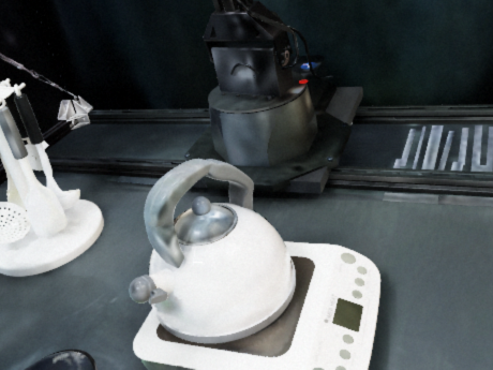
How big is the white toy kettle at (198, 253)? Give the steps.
Physical span ~ 13.6 cm
Edge pixels: (160, 179), (243, 337)
Span in the image = sqrt((243 - 160)**2 + (337 - 179)**2) = 178 px
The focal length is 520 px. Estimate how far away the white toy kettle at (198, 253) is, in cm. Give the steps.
Distance from the camera = focal length * physical span / span in the image = 520 * 13.6 / 178 = 39.7 cm
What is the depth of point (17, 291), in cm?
56.9
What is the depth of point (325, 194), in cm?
61.3
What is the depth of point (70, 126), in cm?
95.3
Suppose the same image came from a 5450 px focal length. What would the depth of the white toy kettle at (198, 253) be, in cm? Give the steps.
Distance from the camera = focal length * physical span / span in the image = 5450 * 13.6 / 178 = 416.4 cm
